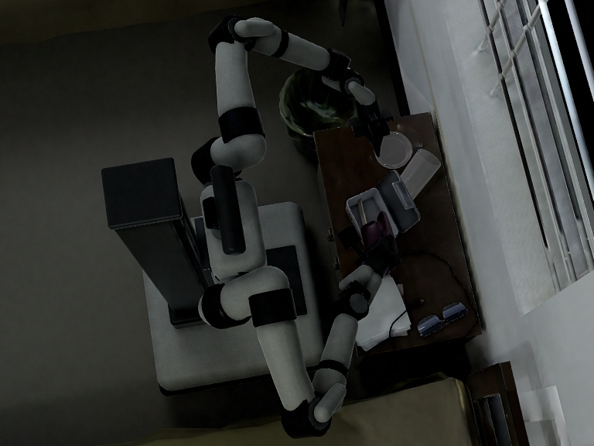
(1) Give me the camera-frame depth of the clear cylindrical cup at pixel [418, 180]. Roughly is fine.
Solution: 237 centimeters from the camera.
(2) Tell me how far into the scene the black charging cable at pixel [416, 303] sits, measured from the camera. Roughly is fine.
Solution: Estimated at 235 centimeters.
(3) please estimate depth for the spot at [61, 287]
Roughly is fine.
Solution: Roughly 281 centimeters from the viewpoint.
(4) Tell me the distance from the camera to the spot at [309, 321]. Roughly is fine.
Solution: I'd say 260 centimeters.
